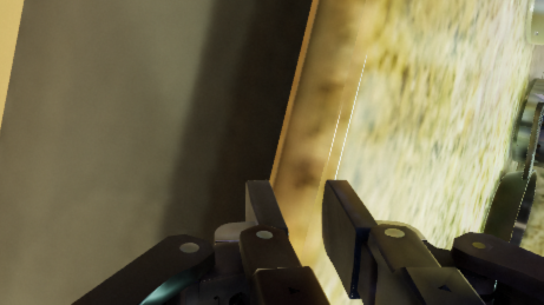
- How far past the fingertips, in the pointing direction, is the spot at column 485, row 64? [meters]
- 0.304 m
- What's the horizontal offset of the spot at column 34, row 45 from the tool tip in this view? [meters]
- 0.129 m left
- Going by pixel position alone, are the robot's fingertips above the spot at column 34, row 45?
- no
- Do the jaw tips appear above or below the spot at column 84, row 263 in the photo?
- above
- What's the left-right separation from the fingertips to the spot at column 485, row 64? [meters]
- 0.227 m right
